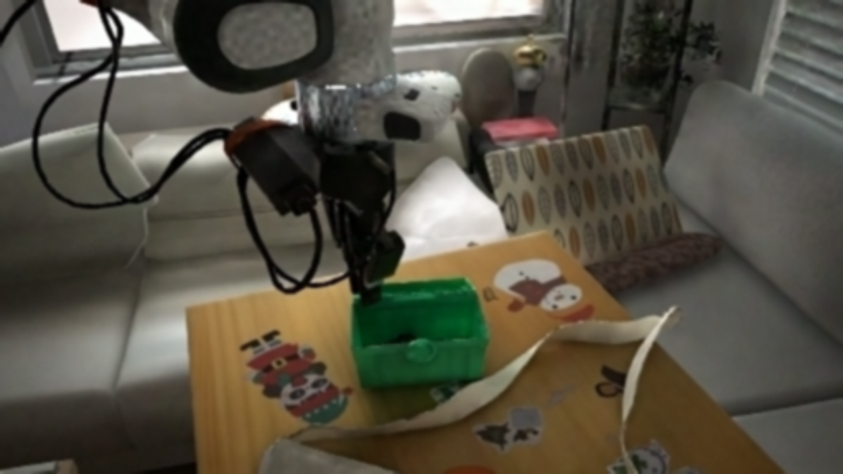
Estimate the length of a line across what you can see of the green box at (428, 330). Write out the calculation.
True span ≈ 14.1 cm
Edges: (350, 337), (485, 326)
Span in the image = √((485 - 350)² + (337 - 326)²) = 135 px
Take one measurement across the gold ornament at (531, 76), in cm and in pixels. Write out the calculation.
True span ≈ 11.2 cm
Edges: (512, 76), (544, 76)
Span in the image = 544 - 512 = 32 px
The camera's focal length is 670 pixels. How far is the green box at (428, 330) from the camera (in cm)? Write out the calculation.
Depth = focal length × true span / span in the image = 670 × 14.1 / 135 = 70.0 cm
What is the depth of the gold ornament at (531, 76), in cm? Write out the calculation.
Depth = focal length × true span / span in the image = 670 × 11.2 / 32 = 234.5 cm
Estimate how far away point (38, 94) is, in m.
2.122
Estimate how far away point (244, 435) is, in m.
0.647
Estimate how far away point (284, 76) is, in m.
0.487
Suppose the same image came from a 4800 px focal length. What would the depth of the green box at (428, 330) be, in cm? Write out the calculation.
Depth = focal length × true span / span in the image = 4800 × 14.1 / 135 = 501.3 cm
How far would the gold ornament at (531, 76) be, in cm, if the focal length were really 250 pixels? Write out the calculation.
Depth = focal length × true span / span in the image = 250 × 11.2 / 32 = 87.5 cm
